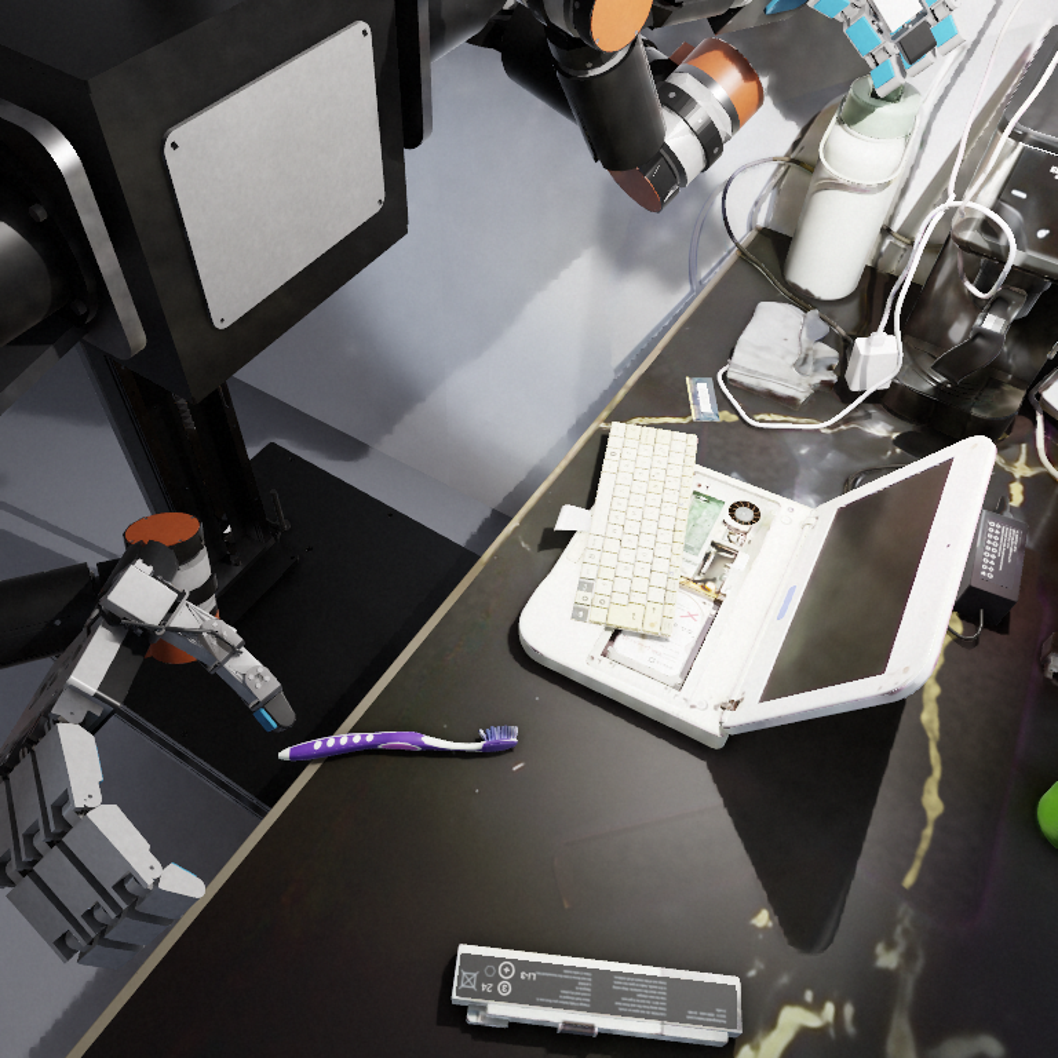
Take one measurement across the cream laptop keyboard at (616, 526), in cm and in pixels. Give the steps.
Actual size ≈ 12.2 cm
Opposite edges: (558, 519), (684, 535)
Size in the image = √((684 - 558)² + (535 - 519)²) = 127 px
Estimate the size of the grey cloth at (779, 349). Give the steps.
Actual size ≈ 11.1 cm
Opposite edges: (742, 334), (833, 371)
Size in the image = √((833 - 742)² + (371 - 334)²) = 98 px
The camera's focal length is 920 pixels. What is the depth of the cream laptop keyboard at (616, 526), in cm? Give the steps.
Distance from the camera = focal length × actual size / size in the image = 920 × 12.2 / 127 = 88.4 cm
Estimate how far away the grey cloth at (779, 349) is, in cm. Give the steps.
Distance from the camera = focal length × actual size / size in the image = 920 × 11.1 / 98 = 104.2 cm
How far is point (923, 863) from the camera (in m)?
0.724
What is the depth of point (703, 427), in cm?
100.2
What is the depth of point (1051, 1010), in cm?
66.4
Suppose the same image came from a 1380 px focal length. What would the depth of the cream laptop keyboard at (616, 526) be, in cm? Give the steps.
Distance from the camera = focal length × actual size / size in the image = 1380 × 12.2 / 127 = 132.6 cm
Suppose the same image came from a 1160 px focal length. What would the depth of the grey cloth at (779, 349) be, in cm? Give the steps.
Distance from the camera = focal length × actual size / size in the image = 1160 × 11.1 / 98 = 131.4 cm
